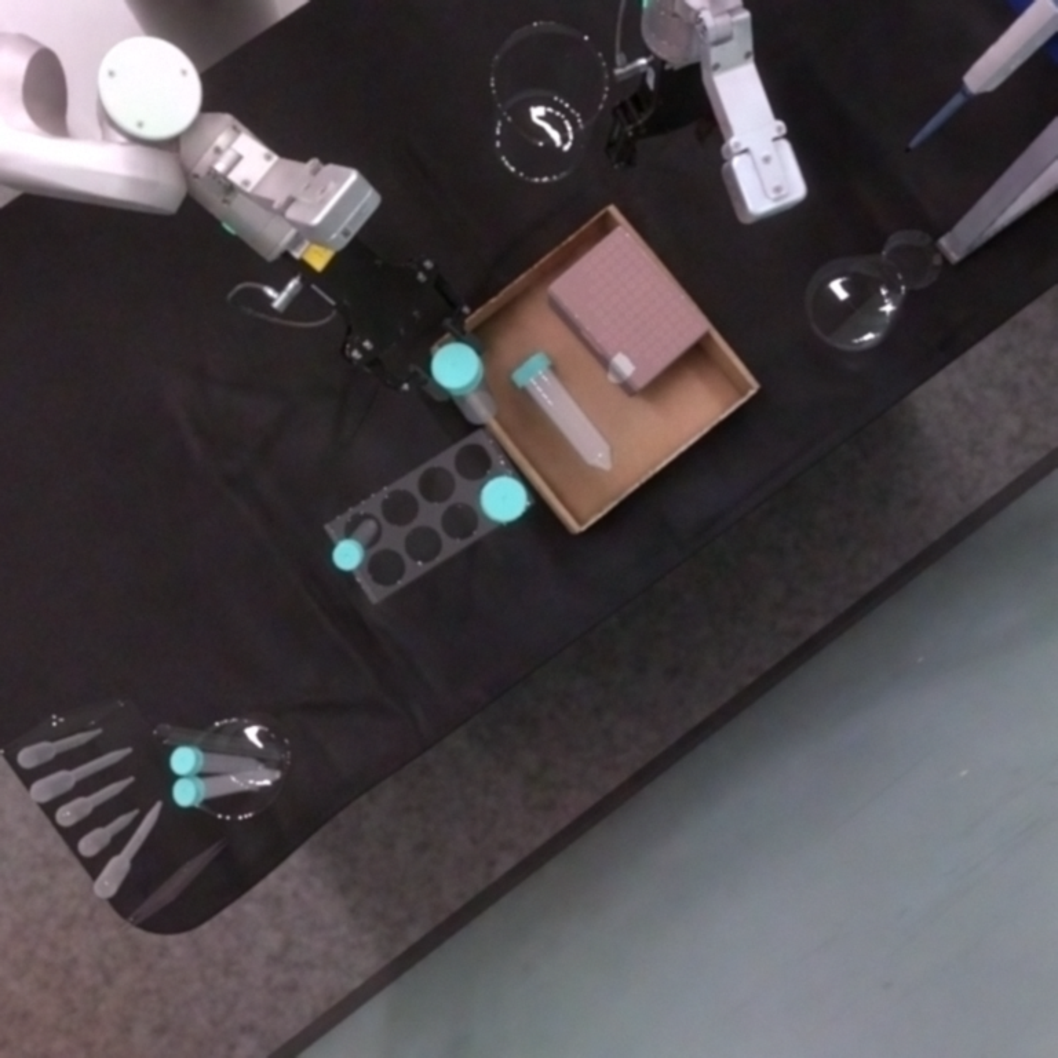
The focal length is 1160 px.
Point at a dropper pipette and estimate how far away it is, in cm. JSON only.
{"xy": [76, 806], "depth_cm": 77.3}
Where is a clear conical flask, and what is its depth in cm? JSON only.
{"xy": [846, 301], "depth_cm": 97.2}
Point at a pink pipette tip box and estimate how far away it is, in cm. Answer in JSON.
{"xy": [621, 317], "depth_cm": 97.3}
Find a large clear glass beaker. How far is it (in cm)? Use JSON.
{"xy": [571, 94], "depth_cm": 102.0}
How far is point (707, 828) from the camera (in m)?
1.298
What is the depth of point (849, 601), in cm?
178.2
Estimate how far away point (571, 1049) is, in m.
0.996
